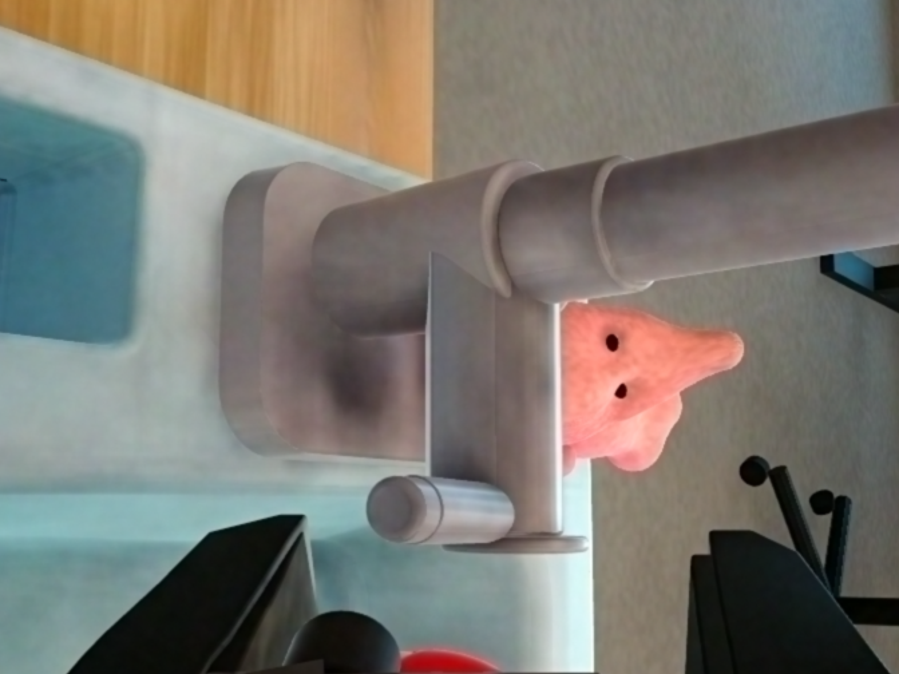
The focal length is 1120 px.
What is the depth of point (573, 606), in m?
0.278
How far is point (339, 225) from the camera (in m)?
0.196
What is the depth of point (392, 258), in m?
0.187
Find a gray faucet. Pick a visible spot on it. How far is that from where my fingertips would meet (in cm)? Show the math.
Where the fingertips would meet: pixel (502, 607), depth ≈ 14.3 cm
Gray faucet: pixel (323, 256), depth ≈ 19.6 cm
Ahead = object depth − fingertip depth = 19.6 − 14.3 = 5.3 cm
Right of the fingertips ≈ -3.6 cm
Down from the fingertips ≈ -5.2 cm
Straight-line distance = √(ahead² + right² + down²) = √(5.3² + (-3.6)² + (-5.2)²) = 8.3 cm
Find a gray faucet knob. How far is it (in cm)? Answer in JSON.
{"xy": [443, 506], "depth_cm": 15.1}
